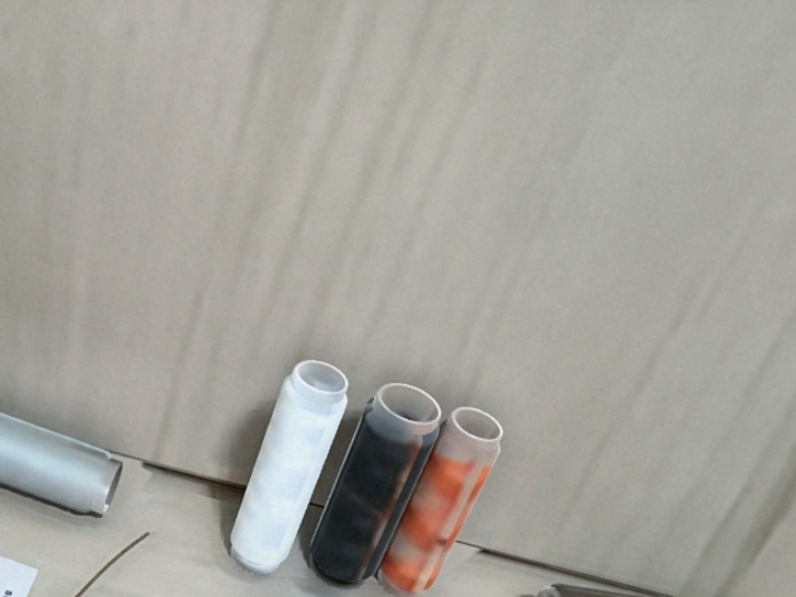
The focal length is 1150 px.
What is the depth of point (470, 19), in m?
0.258
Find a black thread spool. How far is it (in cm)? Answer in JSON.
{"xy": [408, 423], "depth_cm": 28.4}
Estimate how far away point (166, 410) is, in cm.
32.6
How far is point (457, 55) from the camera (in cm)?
26.3
